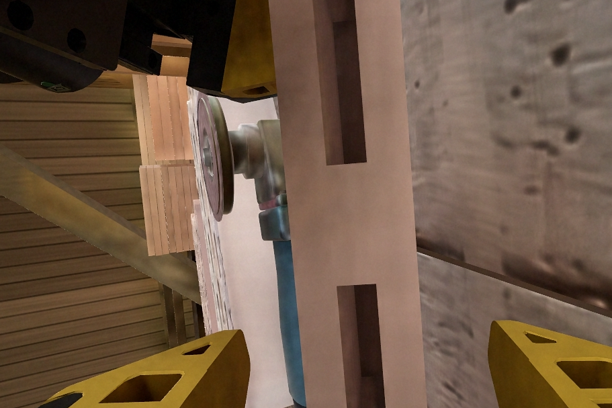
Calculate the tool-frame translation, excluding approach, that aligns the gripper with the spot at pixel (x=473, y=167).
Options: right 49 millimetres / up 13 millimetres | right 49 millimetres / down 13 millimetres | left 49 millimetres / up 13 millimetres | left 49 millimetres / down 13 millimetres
right 49 millimetres / up 13 millimetres
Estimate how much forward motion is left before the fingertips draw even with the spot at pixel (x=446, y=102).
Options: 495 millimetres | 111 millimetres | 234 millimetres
111 millimetres
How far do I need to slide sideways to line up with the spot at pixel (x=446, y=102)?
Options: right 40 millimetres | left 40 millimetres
right 40 millimetres
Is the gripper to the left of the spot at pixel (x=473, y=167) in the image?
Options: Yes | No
Yes
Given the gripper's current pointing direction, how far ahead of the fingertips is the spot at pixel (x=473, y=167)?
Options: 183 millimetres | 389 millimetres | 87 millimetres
87 millimetres
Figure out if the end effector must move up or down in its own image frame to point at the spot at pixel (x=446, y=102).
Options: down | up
up
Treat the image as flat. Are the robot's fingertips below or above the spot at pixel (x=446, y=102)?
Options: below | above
below
